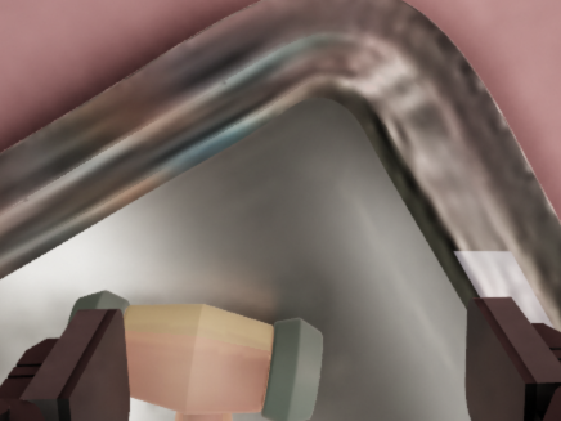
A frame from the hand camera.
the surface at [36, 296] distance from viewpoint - 237 mm
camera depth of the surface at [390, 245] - 233 mm
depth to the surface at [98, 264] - 235 mm
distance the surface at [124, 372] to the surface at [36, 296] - 91 mm
